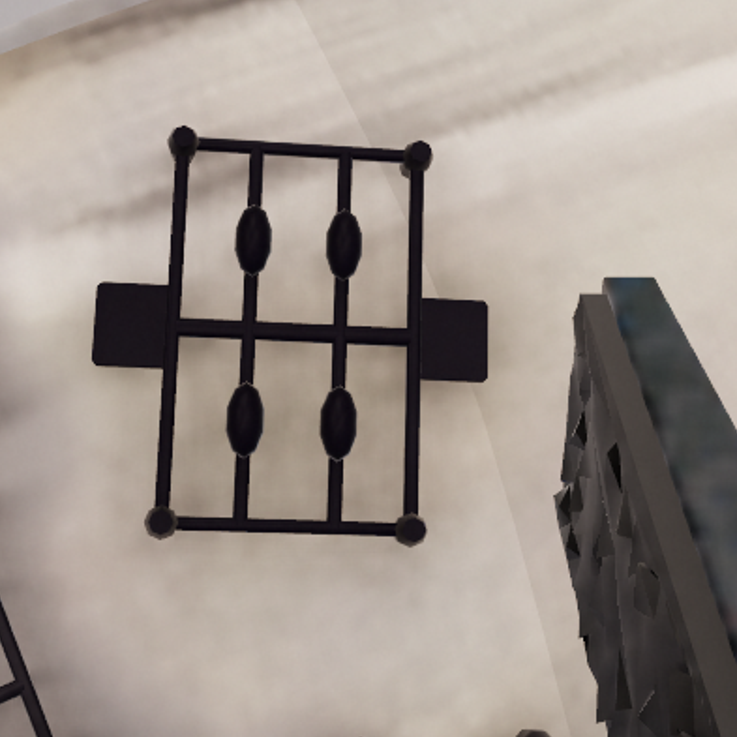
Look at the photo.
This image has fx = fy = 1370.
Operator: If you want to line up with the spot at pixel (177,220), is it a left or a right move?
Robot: To reach the spot at pixel (177,220), the hand has to go left.
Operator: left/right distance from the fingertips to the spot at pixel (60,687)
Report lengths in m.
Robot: The side-to-side move that centers the gripper on the spot at pixel (60,687) is 0.035 m to the left.
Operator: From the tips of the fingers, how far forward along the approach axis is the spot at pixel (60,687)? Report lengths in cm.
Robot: Projected onto the approach axis, the distance from the fingertips to the spot at pixel (60,687) comes to 6.4 cm.
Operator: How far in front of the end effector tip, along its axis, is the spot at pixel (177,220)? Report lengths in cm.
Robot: Along the tool axis, the spot at pixel (177,220) sits beyond the tool tip by 10.3 cm.
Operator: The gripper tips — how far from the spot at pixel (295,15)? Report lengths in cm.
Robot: Distance from the claw tips to the spot at pixel (295,15) is estimated at 13.5 cm.
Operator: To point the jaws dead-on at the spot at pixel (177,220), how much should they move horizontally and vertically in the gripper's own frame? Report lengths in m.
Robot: In the gripper's own frame, pointing the fingers straight at the spot at pixel (177,220) calls for a shift of 0.018 m to the left and 0.030 m down.
